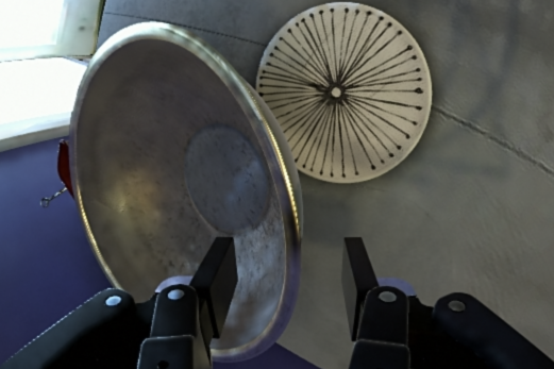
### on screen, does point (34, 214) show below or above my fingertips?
above

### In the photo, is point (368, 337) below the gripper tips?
yes

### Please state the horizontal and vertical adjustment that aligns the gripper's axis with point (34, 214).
left by 14.2 inches; down by 2.3 inches

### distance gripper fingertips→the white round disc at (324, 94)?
3.6 inches

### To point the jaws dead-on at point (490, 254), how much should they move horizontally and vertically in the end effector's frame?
right by 4.6 inches; down by 0.8 inches

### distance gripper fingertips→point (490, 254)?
4.8 inches

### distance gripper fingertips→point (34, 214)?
16.0 inches

